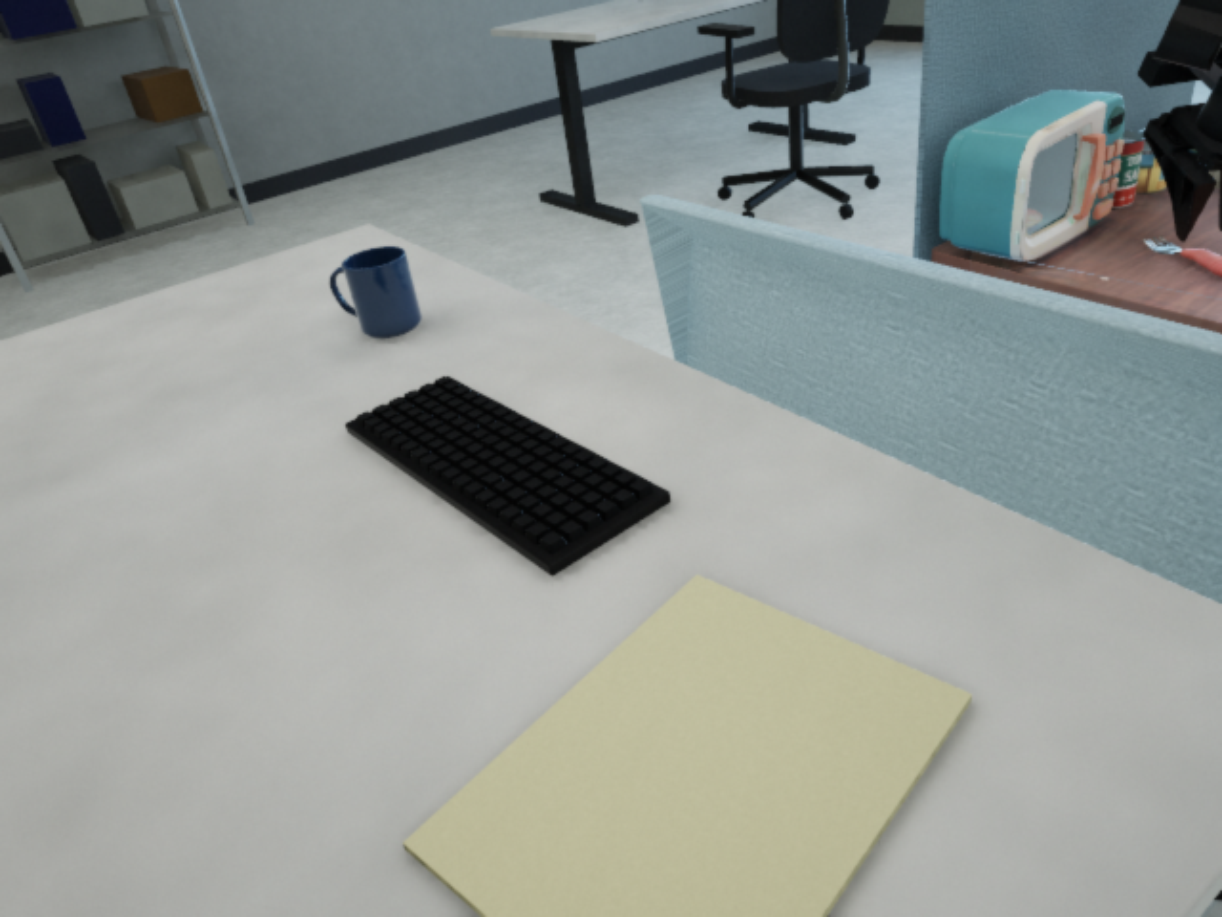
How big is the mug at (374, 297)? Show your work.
Real size ≈ 12.1 cm
Edge pixels: (363, 250), (385, 337)
Size in pixels = √((385 − 363)² + (337 − 250)²) = 90 px
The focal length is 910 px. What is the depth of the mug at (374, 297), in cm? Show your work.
Distance from the camera = focal length × real size ÷ size in pixels = 910 × 12.1 ÷ 90 = 122.3 cm
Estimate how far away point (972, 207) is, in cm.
104.7
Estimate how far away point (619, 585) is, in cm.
69.7
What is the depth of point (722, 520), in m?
0.749
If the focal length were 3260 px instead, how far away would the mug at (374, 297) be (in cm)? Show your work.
Distance from the camera = focal length × real size ÷ size in pixels = 3260 × 12.1 ÷ 90 = 438.3 cm
